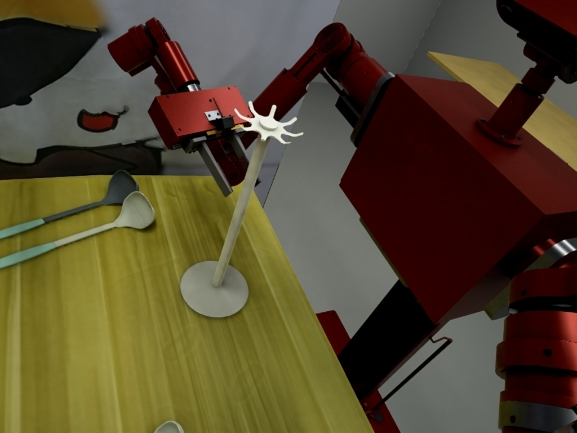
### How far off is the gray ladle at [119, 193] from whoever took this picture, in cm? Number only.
96.8

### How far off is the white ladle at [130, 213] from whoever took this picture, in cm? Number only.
93.0

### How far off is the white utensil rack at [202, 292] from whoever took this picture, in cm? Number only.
83.9

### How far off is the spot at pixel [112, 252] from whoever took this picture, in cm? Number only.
85.2

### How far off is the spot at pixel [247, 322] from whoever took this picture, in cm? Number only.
83.4

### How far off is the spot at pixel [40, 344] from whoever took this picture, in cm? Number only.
68.3

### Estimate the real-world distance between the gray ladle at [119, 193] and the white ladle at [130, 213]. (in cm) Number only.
7.3

